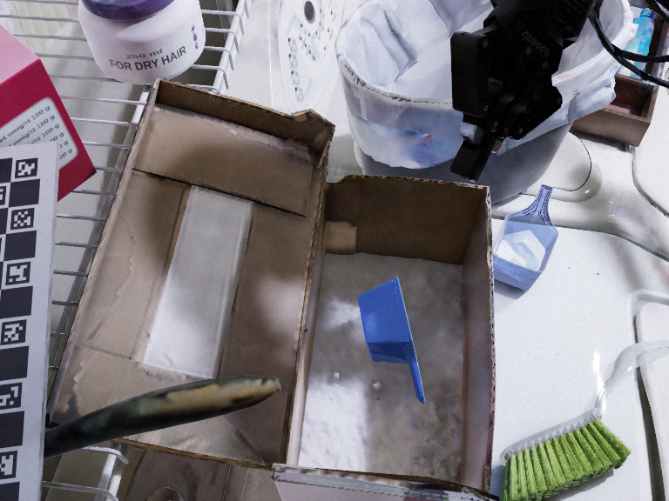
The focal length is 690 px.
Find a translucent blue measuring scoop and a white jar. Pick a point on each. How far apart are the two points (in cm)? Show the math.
Translucent blue measuring scoop: at (515, 244), depth ≈ 86.5 cm
White jar: at (165, 56), depth ≈ 60.2 cm
Offset in the image plane ≈ 40.9 cm
Depth offset = 86.5 - 60.2 = 26.3 cm
Distance = √(offset in the image plane² + depth offset²) = √(40.9² + 26.3²) = 48.6 cm
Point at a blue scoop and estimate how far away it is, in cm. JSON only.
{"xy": [392, 336], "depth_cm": 65.2}
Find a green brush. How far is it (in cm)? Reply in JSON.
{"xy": [537, 452], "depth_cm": 73.0}
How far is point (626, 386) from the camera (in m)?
0.797
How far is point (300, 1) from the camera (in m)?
0.991
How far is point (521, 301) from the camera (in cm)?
85.2
